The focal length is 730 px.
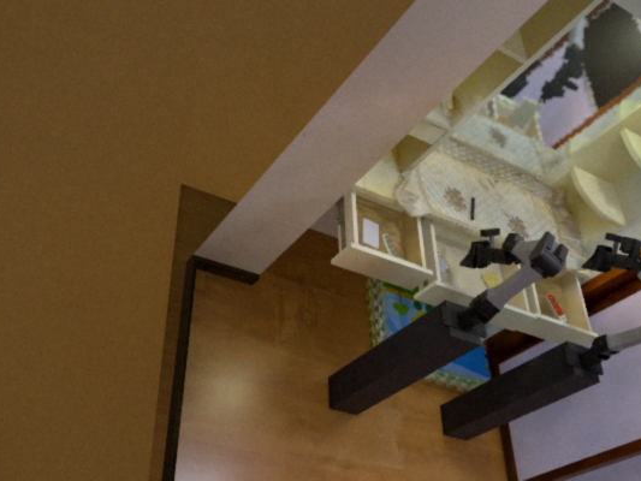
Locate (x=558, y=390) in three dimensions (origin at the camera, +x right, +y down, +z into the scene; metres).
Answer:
(0.935, 0.587, 2.876)

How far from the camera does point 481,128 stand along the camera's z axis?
9.520ft

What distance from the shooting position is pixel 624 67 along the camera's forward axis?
8.723 ft

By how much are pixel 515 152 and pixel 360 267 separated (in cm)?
91.5

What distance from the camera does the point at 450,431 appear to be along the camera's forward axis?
3.245 metres

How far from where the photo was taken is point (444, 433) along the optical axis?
3.273 m

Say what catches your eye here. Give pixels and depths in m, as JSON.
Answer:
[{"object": "small white box", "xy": [369, 233], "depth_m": 2.691}, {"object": "white furniture", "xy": [396, 221], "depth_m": 2.827}]

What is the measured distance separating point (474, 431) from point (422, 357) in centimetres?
81.1

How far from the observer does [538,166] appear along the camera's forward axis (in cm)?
310.5

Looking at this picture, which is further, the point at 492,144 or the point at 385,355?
the point at 492,144

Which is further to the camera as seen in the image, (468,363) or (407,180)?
(468,363)

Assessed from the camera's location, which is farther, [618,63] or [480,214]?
[480,214]

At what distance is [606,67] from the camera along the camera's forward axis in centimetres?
265.7

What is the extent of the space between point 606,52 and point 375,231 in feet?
3.386

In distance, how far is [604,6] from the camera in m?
2.433

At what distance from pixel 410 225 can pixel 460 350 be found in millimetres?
517

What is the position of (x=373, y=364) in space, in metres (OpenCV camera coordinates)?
(0.205, 0.481, 2.823)

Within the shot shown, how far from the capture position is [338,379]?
300.8 centimetres
